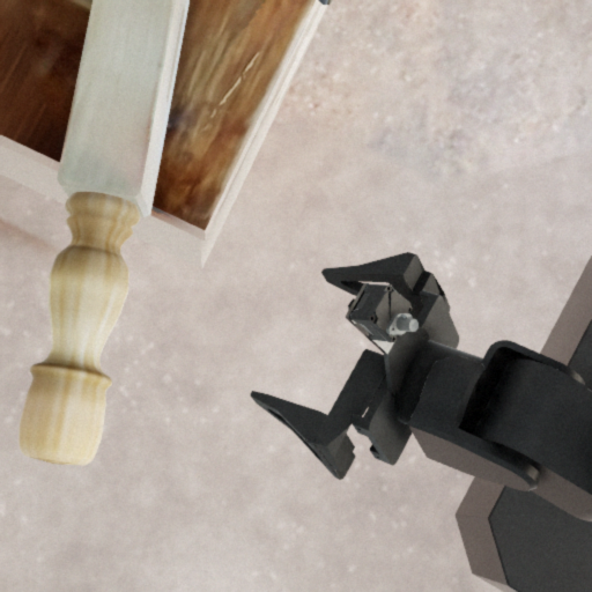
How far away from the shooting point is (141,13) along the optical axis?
2.912 feet

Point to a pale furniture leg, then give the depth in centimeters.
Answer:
(113,145), 86.5 centimeters

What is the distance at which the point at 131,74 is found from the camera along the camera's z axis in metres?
0.877

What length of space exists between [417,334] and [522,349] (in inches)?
2.54

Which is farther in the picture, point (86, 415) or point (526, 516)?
point (526, 516)

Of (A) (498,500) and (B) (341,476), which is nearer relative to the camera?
(B) (341,476)

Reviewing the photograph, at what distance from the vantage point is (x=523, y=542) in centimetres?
142.2

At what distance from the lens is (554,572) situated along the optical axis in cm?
141.8

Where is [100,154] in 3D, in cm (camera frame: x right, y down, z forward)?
(-15.2, -11.0, 86.4)

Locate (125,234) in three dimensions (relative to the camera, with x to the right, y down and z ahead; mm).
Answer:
(-134, -49, 876)

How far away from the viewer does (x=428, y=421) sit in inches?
26.65

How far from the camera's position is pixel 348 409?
69.6cm

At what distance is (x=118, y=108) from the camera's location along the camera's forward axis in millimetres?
871

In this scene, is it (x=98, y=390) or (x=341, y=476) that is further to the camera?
(x=98, y=390)

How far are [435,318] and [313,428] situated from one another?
0.108 metres

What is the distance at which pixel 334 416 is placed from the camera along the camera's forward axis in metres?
0.695

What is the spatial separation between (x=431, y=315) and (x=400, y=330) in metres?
0.078

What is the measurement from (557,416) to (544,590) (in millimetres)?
828
